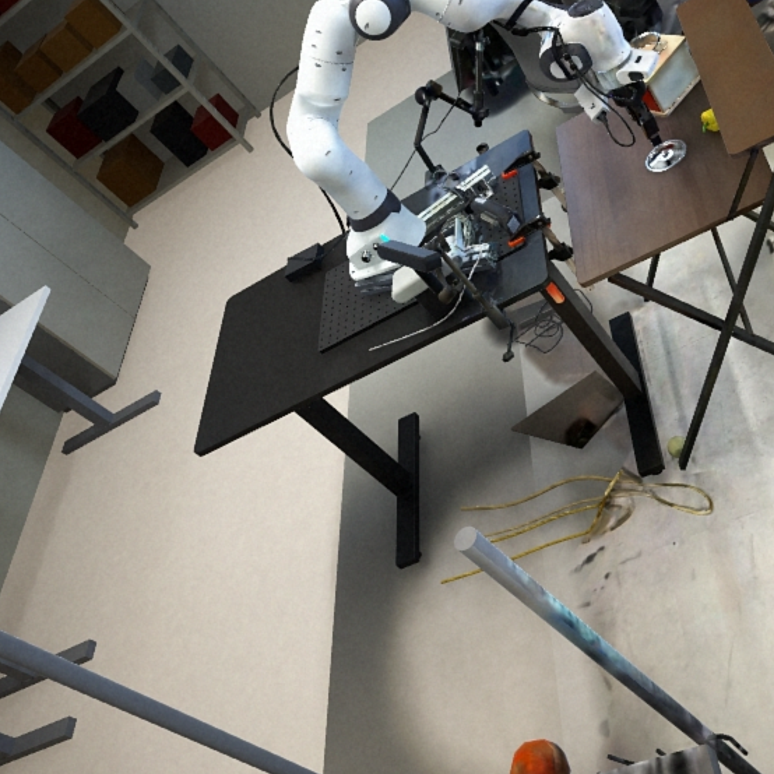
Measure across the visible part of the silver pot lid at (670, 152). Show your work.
Actual span ≈ 9.9 cm
Endpoints: (645, 165), (685, 145)
Span in pixels = √((685 - 645)² + (165 - 145)²) = 45 px
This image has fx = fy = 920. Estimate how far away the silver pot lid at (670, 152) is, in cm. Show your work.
Depth = focal length × actual span / span in pixels = 920 × 9.9 / 45 = 202.4 cm
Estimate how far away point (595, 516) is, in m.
2.540
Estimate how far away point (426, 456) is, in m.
3.080
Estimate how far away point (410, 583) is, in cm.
278.7
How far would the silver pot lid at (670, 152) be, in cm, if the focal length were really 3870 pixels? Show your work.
Depth = focal length × actual span / span in pixels = 3870 × 9.9 / 45 = 851.4 cm
